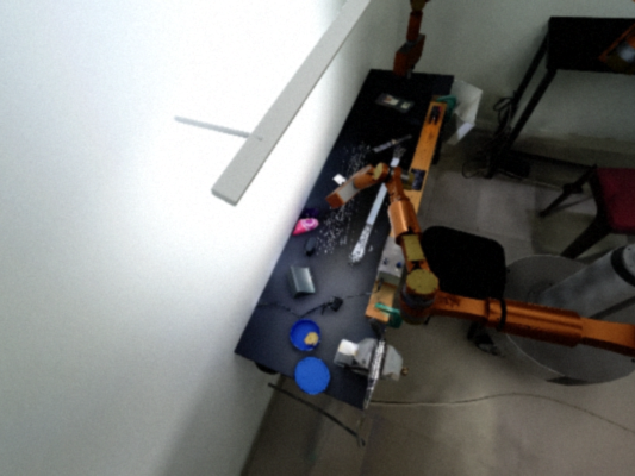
Which is the far one, the cushioned stool @ (624, 192) or the blue tub @ (303, 331)?
the cushioned stool
I'd like to know how much farther the point at (551, 401) is than the grey metal machine @ (373, 356) from where the camera is. [m] Round it.
roughly 0.7 m
How far does the point at (384, 242) lie from the point of view of this shot? [m] Round it.
roughly 1.1 m
The point at (547, 232) — depth? [m] Round it.
roughly 1.9 m
